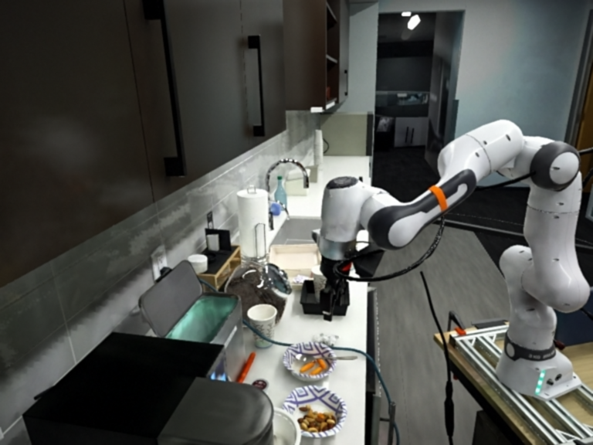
Query: Kindly provide the distance between the white paper towel roll seen at (251,247) and the paper cup seen at (259,314). [millimetres] Answer in a sentence.
Result: My estimate is 524 millimeters.
Query: Okay, the white paper towel roll seen at (251,247) versus the patterned bowl seen at (292,351): which one's closer to the camera? Tell me briefly.
Result: Going with the patterned bowl.
Query: What's the distance between the patterned bowl seen at (292,351) and point (298,363) in millimetres? Tell me briefly.
Result: approx 37 millimeters
